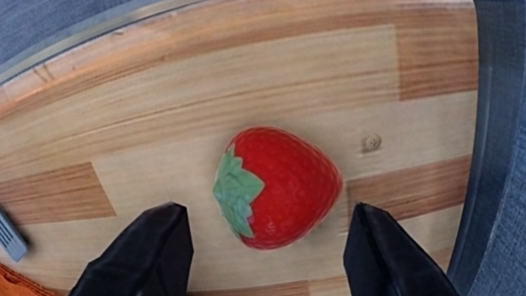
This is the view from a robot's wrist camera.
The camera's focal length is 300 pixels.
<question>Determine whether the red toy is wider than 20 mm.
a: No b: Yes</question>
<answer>b</answer>
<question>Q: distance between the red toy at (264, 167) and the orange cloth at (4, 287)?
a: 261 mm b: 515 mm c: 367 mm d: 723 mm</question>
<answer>a</answer>
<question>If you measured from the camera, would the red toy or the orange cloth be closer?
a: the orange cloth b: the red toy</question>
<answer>b</answer>
